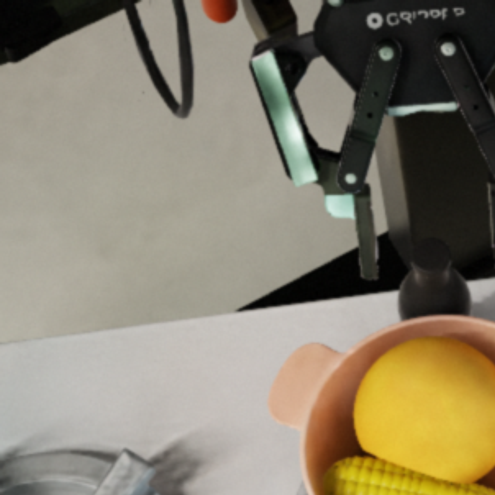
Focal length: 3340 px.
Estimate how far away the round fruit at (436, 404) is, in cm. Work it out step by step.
Actual size ≈ 5.9 cm
Endpoints: (415, 470), (458, 341)
Apparent size = √((458 − 415)² + (470 − 341)²) = 136 px
Distance from the camera = focal length × actual size / apparent size = 3340 × 5.9 / 136 = 144.9 cm
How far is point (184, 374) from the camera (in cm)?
147.9
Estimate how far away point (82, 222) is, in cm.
250.8
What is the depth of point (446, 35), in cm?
137.6
